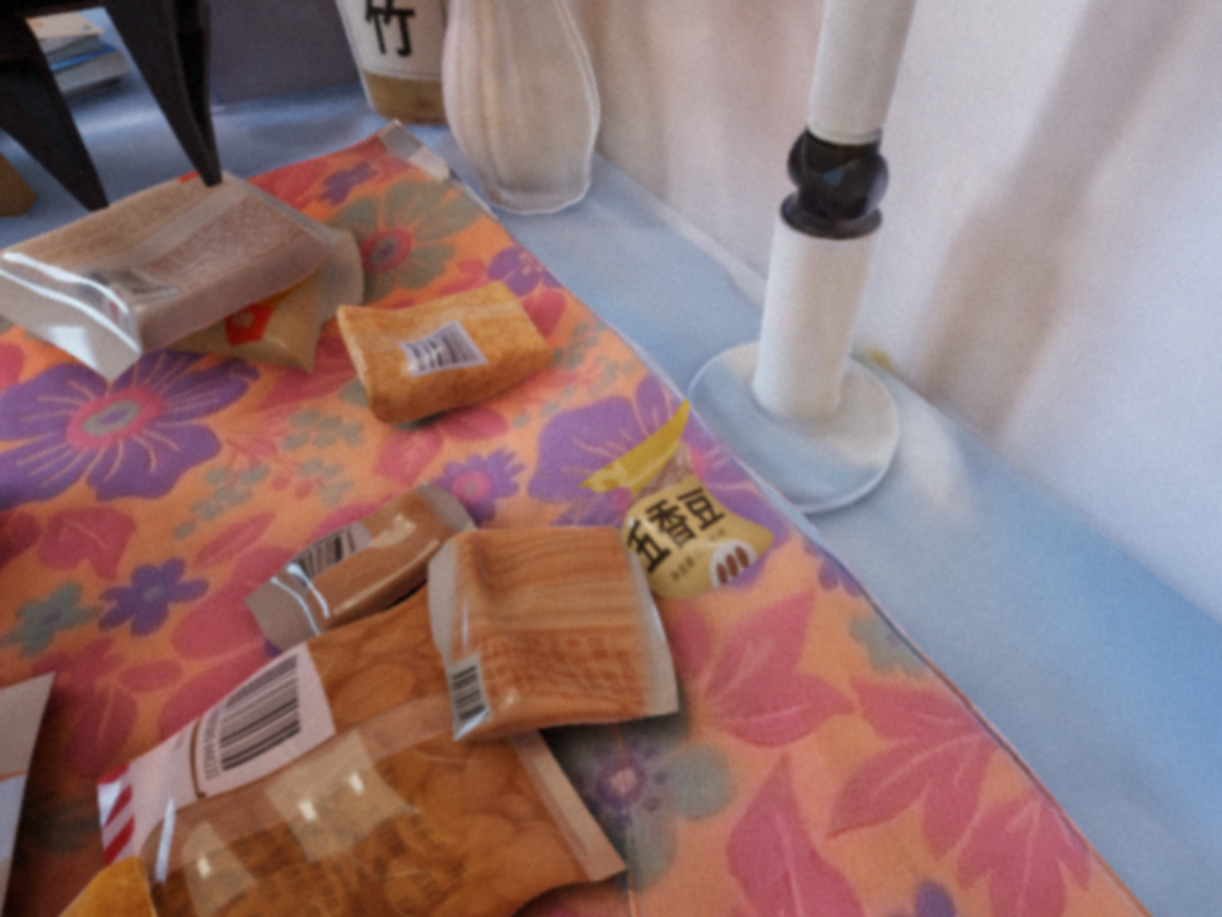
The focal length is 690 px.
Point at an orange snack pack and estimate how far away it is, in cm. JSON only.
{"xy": [437, 355], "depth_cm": 32.3}
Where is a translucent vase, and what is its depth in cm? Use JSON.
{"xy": [491, 73], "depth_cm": 40.1}
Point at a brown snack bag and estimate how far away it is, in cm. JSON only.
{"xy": [259, 848], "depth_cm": 18.6}
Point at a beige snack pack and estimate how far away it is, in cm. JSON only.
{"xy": [153, 275], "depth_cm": 34.0}
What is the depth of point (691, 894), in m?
0.214
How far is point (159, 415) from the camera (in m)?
0.332
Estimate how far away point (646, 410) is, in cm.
31.9
